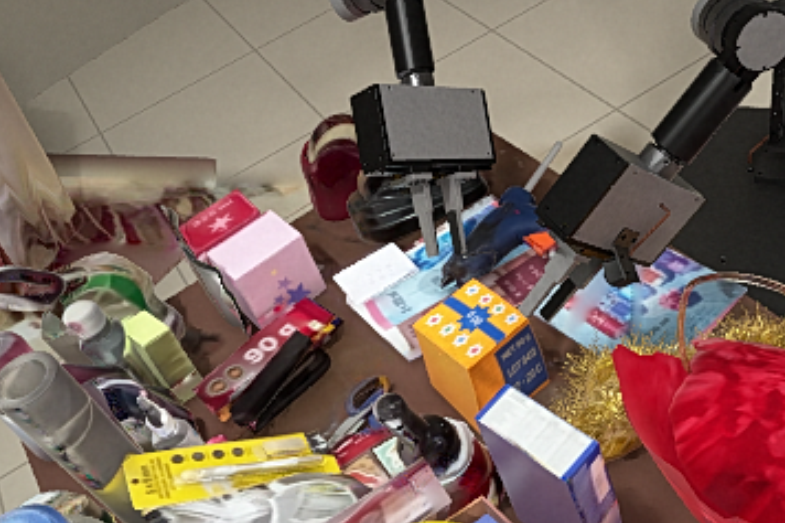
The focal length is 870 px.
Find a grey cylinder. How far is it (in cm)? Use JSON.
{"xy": [45, 393], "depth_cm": 77.3}
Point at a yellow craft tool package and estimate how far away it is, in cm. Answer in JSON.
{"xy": [217, 464], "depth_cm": 88.7}
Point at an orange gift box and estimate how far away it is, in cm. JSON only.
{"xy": [455, 385], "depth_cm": 90.2}
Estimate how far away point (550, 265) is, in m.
0.791
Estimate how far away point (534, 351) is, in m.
0.896
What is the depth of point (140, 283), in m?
1.065
